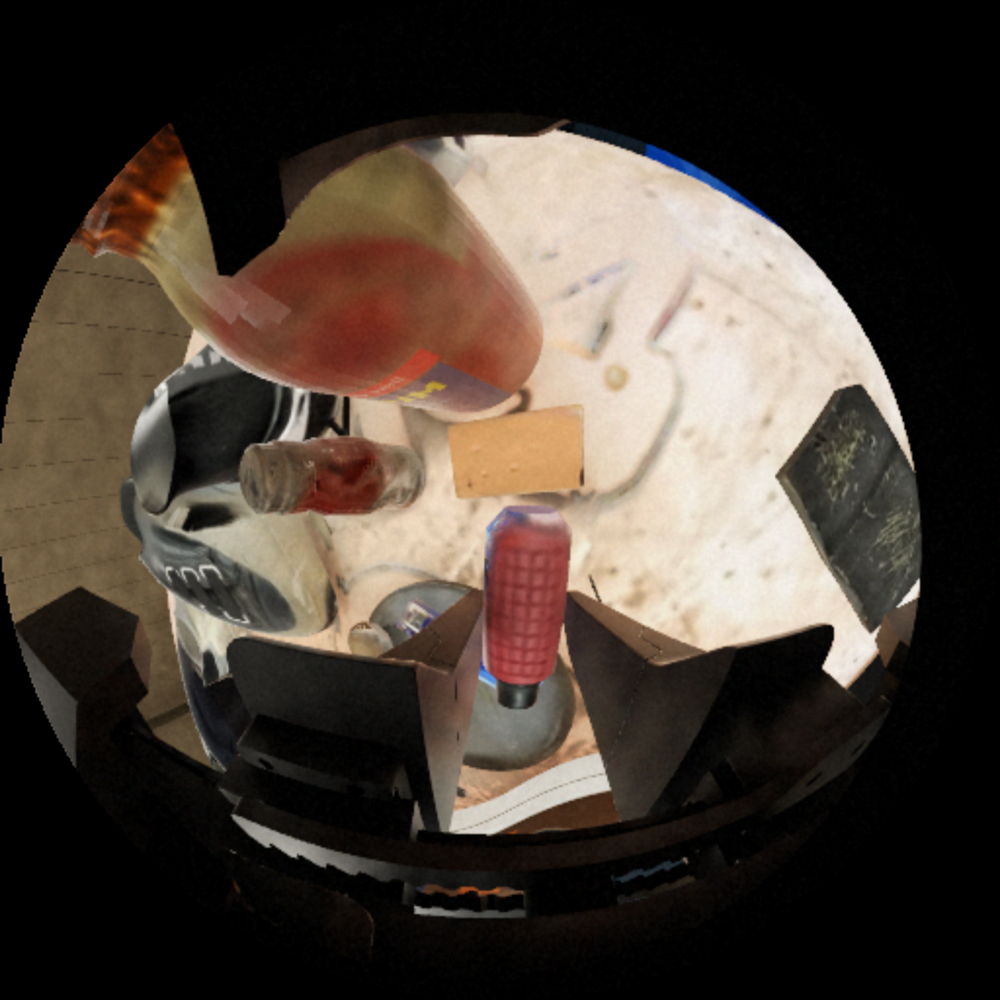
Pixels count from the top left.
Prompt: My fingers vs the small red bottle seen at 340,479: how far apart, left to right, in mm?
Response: Just about 67 millimeters to the left.

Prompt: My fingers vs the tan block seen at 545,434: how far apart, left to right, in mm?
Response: Just about 13 millimeters to the right.

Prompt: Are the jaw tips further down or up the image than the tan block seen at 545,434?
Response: In the image, the jaw tips appear further down.

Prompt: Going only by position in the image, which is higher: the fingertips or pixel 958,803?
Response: The fingertips are higher in the image.

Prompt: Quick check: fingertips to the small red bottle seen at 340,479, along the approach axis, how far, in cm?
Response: 2.4 centimeters in the pointing direction.

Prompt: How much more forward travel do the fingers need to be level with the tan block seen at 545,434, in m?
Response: About 0.043 meters.

